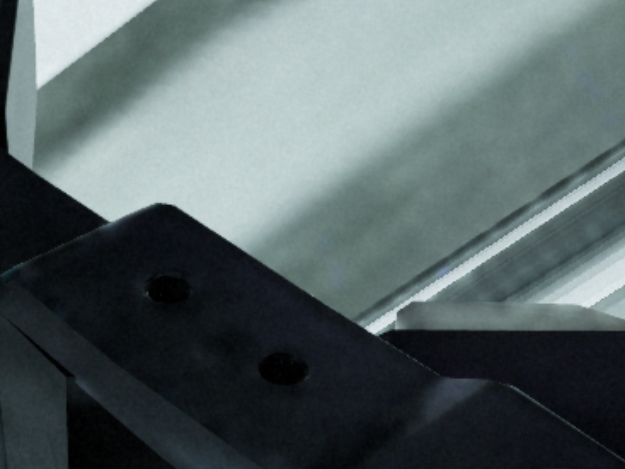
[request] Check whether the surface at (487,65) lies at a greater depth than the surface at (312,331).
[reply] Yes
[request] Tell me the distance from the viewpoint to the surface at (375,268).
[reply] 27.9 inches from the camera.
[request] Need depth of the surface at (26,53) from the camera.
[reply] That's 5.4 inches.
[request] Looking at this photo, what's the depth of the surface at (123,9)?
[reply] Looks like 15.8 inches.
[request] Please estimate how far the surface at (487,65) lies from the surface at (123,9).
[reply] My estimate is 14.7 inches.
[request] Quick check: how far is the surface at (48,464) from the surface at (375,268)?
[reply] approx 24.3 inches
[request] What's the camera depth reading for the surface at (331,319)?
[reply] 3.4 inches, roughly.
